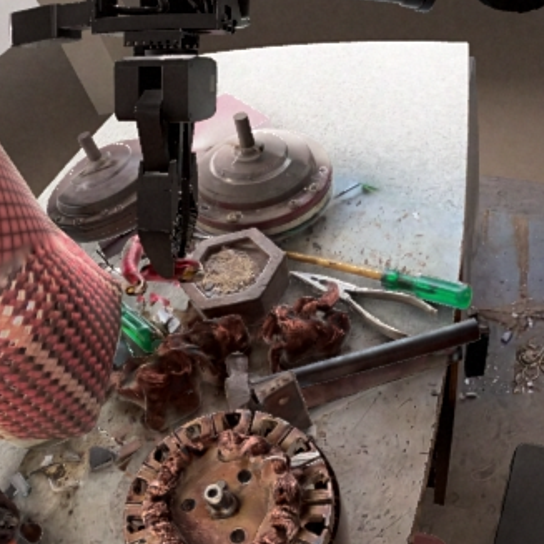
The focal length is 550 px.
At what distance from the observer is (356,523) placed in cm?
39.2

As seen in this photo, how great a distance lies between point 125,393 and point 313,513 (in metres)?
0.290

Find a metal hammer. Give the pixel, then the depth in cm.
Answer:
(375, 358), 47.0 cm

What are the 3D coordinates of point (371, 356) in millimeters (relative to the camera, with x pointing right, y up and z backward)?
(88, -73, -470)

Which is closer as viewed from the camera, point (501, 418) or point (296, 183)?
point (296, 183)

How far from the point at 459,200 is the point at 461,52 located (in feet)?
1.354

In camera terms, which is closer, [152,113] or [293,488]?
[293,488]

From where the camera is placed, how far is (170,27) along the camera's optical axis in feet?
1.153

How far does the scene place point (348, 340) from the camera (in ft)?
1.700

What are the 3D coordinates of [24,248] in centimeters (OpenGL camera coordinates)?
(-15.4, 1.8, -31.7)

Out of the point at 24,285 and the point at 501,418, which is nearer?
the point at 24,285

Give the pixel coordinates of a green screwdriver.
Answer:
[436,290]

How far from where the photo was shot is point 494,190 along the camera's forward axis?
1.824 meters

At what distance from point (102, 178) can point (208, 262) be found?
0.200m

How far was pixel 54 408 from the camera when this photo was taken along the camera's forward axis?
38.1cm

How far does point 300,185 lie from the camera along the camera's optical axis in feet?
2.039

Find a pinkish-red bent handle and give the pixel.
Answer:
(127, 263)

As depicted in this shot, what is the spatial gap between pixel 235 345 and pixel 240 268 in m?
0.086

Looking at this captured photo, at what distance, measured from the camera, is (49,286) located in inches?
13.28

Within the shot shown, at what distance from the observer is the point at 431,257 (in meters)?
0.566
